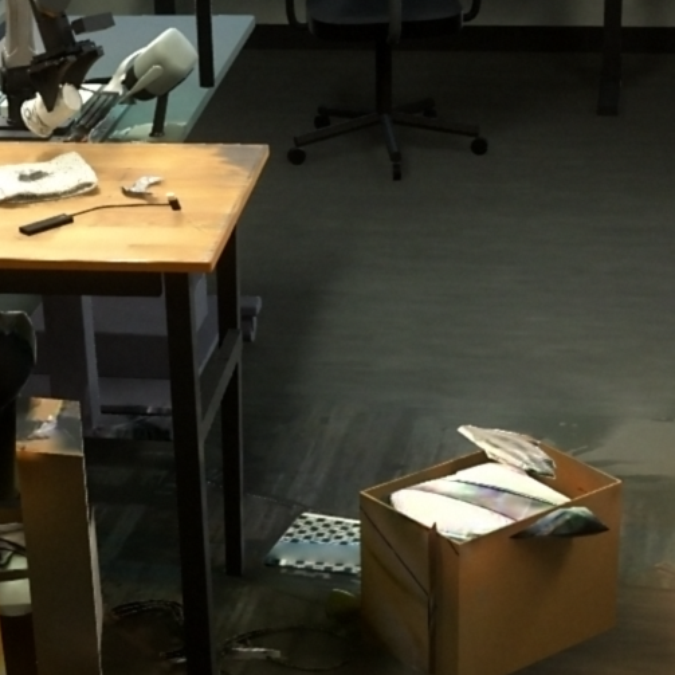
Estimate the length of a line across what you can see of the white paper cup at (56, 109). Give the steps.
Real size ≈ 11.2 cm
Edges: (25, 123), (82, 99)
Size in the image = √((82 − 25)² + (123 − 99)²) = 62 px
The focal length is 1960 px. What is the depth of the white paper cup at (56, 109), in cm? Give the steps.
Depth = focal length × real size / size in the image = 1960 × 11.2 / 62 = 354.1 cm
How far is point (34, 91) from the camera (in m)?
3.95
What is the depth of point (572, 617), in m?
3.60
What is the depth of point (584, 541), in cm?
355.2
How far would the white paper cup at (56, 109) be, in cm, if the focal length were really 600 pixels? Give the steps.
Depth = focal length × real size / size in the image = 600 × 11.2 / 62 = 108.4 cm
